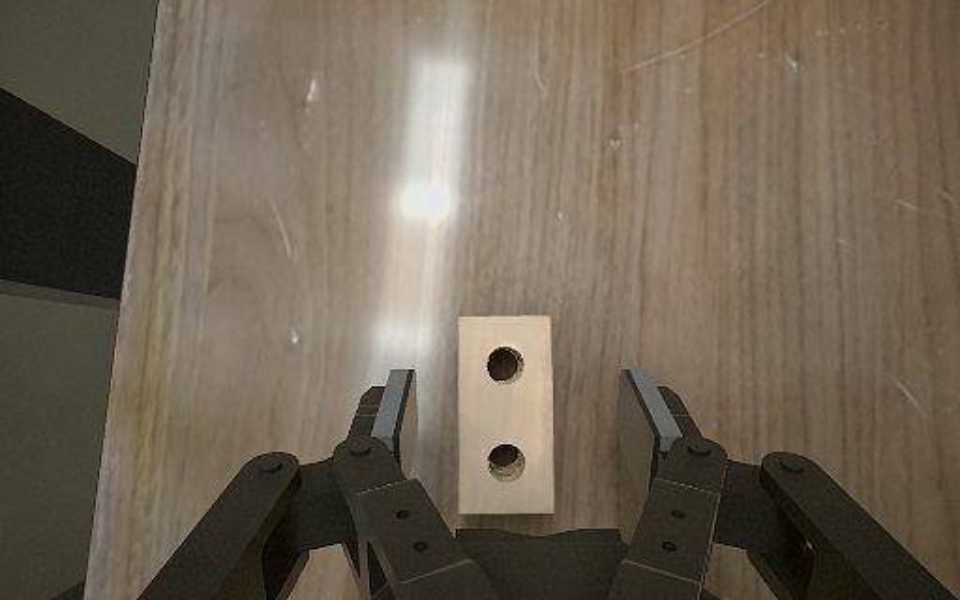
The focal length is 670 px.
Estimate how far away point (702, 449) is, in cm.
14.5
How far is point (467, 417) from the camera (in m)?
0.206
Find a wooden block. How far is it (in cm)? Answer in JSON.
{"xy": [529, 480], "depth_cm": 20.4}
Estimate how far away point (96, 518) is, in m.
0.233
